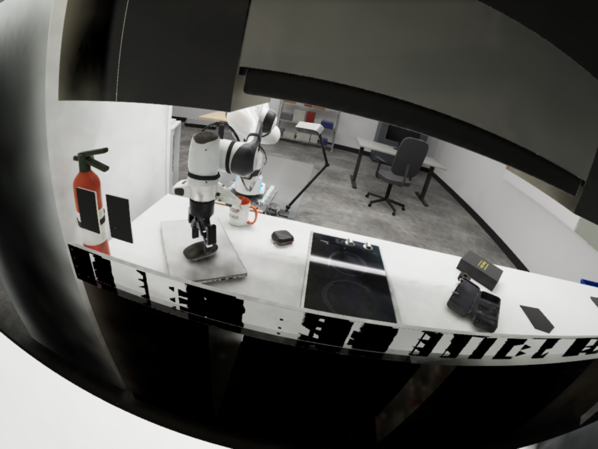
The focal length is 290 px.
**Depth estimate for the point at <145, 333>, please. In cm, please. A rough figure will do. Use a full sentence.**
In camera coordinates, the point at <145, 333> has a depth of 78 centimeters.

**Which is nearer to the camera, would you say: the open black case at <470, 297> or the point at <36, 161>? Use a full sentence.**
Out of the open black case at <470, 297> and the point at <36, 161>, closest to the camera is the point at <36, 161>.

**Is the point at <504, 376> or the point at <466, 30> the nearer one? Use a full sentence.**
Of the two, the point at <504, 376> and the point at <466, 30>, the one nearest the camera is the point at <466, 30>.

**Say the depth of the point at <253, 350>. In cm, please. A rough figure will do. Use a full sentence.**
The distance from the camera to the point at <253, 350> is 84 centimeters.

**How far apart are the point at <504, 376> and the open black case at <470, 297> in real space, point to point in cm? A rough figure will do. Use a full sentence.**
Between the point at <504, 376> and the open black case at <470, 297>, the distance is 34 centimeters.

